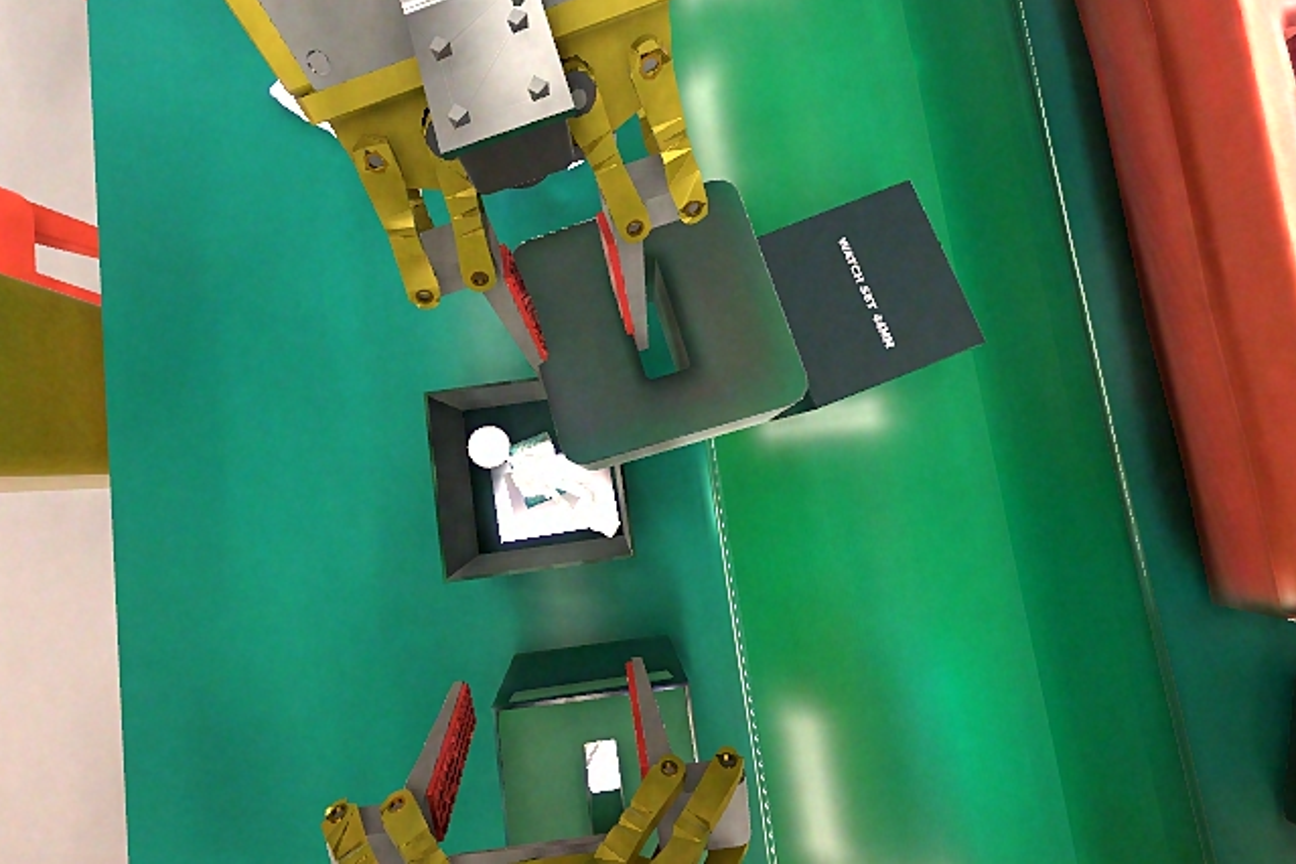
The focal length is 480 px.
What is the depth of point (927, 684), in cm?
34.0
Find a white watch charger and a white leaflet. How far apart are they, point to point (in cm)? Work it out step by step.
White watch charger: pixel (491, 453), depth ≈ 32.2 cm
White leaflet: pixel (504, 504), depth ≈ 33.5 cm
Difference in the image plane ≈ 3.6 cm
Depth difference = 33.5 - 32.2 = 1.3 cm
Straight-line distance = √(difference in the image plane² + depth difference²) = √(3.6² + 1.3²) = 3.8 cm
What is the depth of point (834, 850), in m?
0.331
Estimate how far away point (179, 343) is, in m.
0.352
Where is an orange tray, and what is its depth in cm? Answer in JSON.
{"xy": [1161, 169], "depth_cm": 34.0}
